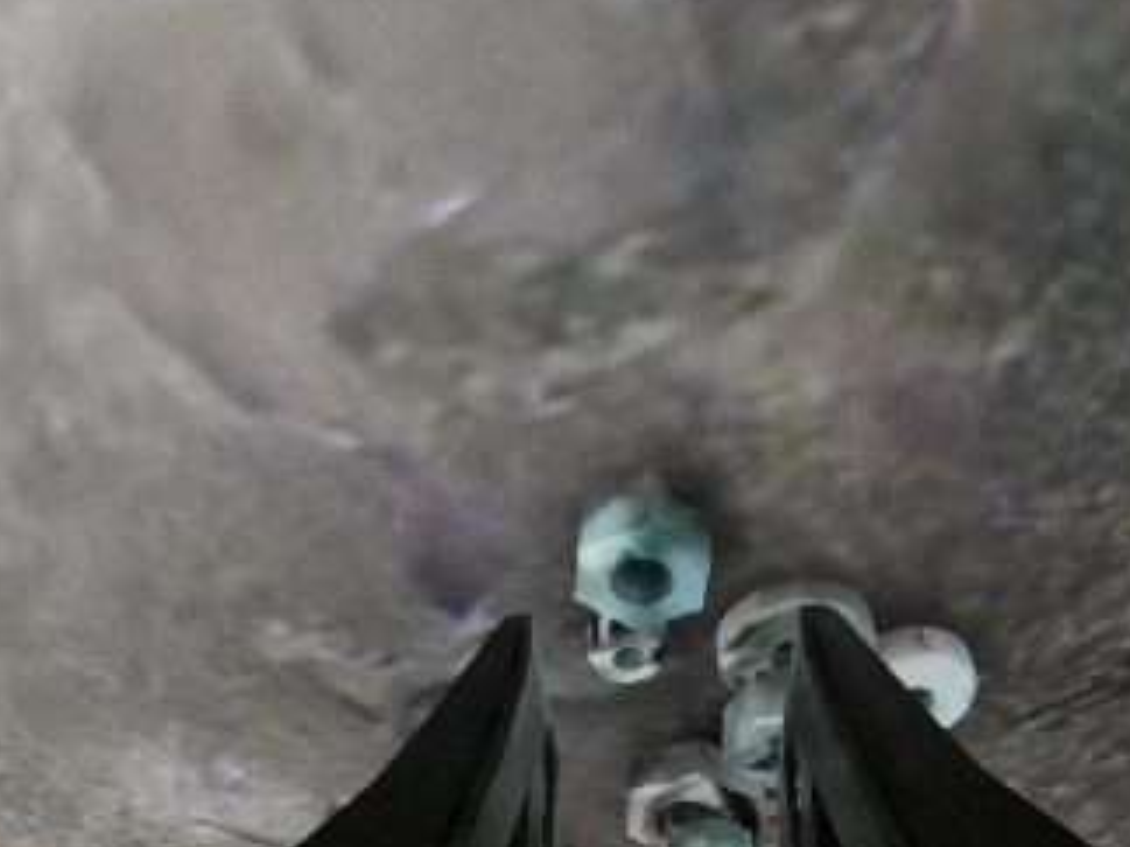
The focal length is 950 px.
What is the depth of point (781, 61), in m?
0.094
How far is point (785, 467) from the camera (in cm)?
11.8
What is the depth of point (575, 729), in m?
0.144
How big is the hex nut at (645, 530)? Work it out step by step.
Physical size ~ 2.0 cm
Edges: (638, 625), (650, 473)
Apparent size = sqrt((650 - 638)**2 + (625 - 473)**2) = 152 px
